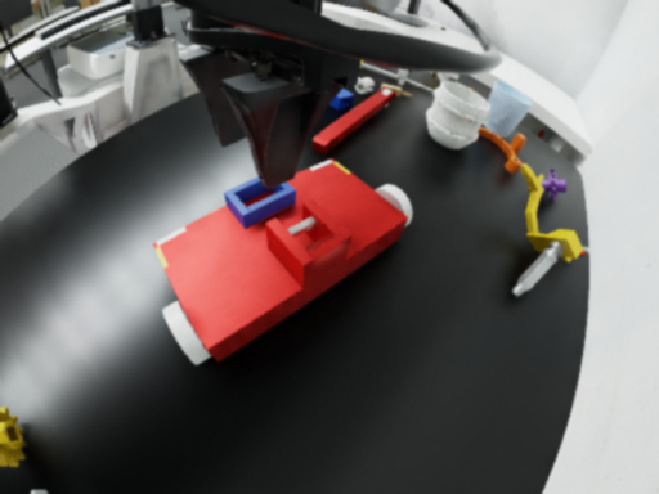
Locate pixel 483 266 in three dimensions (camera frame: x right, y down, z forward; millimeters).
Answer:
(146, 19, 248)

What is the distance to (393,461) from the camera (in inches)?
5.82

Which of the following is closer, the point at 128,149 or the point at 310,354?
the point at 310,354

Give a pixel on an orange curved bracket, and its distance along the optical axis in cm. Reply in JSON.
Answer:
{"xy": [516, 142], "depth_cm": 37.4}

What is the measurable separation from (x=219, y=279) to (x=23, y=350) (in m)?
0.198

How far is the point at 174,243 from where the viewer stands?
0.182 m

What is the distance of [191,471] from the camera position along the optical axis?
0.409ft

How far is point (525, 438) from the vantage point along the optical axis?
15.9cm

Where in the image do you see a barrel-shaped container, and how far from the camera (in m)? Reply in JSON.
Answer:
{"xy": [460, 106], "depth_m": 0.296}

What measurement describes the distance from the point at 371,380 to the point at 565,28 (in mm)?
1306

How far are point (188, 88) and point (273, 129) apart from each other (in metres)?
0.586

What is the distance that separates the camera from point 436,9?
33.89 inches

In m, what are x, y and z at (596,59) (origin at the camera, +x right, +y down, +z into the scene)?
(1.002, -0.703, 0.579)

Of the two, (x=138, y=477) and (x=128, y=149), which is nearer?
(x=138, y=477)

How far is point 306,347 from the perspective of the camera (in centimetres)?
18.5

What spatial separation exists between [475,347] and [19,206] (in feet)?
1.644

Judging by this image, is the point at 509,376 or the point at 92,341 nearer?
the point at 92,341

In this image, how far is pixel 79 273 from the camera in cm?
17.9

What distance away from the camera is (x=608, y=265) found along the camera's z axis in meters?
0.247

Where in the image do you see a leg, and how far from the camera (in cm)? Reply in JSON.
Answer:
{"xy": [376, 104], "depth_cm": 34.5}

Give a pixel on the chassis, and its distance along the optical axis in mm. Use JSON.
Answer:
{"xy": [229, 283], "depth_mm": 168}

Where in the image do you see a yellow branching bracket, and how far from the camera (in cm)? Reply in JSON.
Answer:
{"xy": [557, 243], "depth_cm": 21.9}
